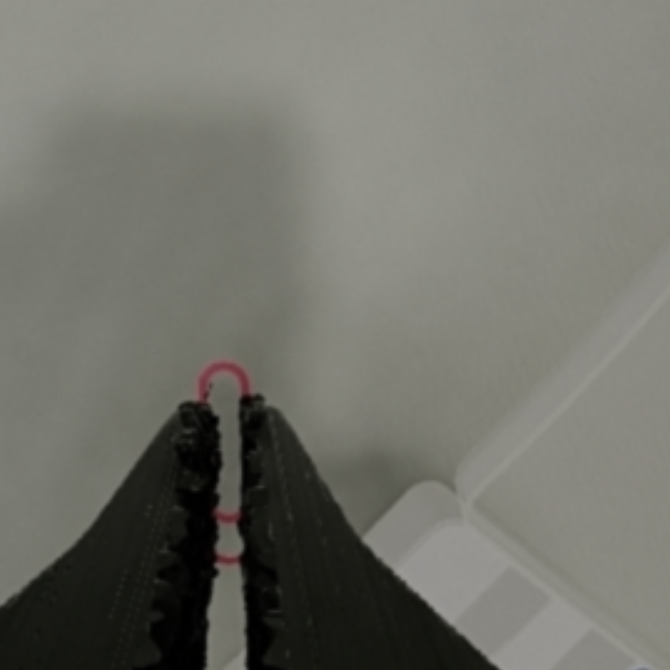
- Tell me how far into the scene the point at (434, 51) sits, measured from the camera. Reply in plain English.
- 126 millimetres from the camera.
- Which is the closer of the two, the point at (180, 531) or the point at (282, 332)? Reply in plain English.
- The point at (180, 531).
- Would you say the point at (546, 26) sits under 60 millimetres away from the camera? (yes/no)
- No.
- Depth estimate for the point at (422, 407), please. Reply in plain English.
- The depth is 137 millimetres.
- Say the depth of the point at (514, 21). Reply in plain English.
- 127 millimetres from the camera.
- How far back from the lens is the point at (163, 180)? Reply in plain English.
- Roughly 125 millimetres from the viewpoint.
